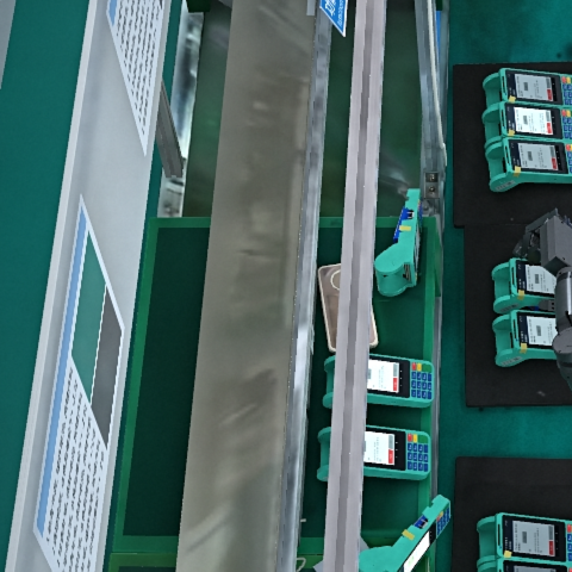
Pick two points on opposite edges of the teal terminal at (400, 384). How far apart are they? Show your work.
True size ~ 7.9 cm
Edges: (398, 405), (403, 357)
Size in pixels = sqrt((403 - 398)**2 + (405 - 357)**2) = 48 px
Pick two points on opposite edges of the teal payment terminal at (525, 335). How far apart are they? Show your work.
True size ~ 8.1 cm
Edges: (523, 309), (527, 358)
Size in pixels = sqrt((527 - 523)**2 + (358 - 309)**2) = 49 px
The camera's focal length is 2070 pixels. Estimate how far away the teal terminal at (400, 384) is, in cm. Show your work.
Distance from the camera = focal length * true size / size in pixels = 2070 * 7.9 / 48 = 340.7 cm
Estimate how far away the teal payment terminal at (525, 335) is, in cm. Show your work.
Distance from the camera = focal length * true size / size in pixels = 2070 * 8.1 / 49 = 342.2 cm
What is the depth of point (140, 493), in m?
3.19
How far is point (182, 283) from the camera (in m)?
3.39
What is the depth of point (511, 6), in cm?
379.9
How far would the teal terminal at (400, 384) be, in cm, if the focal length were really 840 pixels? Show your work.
Distance from the camera = focal length * true size / size in pixels = 840 * 7.9 / 48 = 138.2 cm
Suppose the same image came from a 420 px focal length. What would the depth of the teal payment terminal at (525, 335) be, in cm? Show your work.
Distance from the camera = focal length * true size / size in pixels = 420 * 8.1 / 49 = 69.4 cm
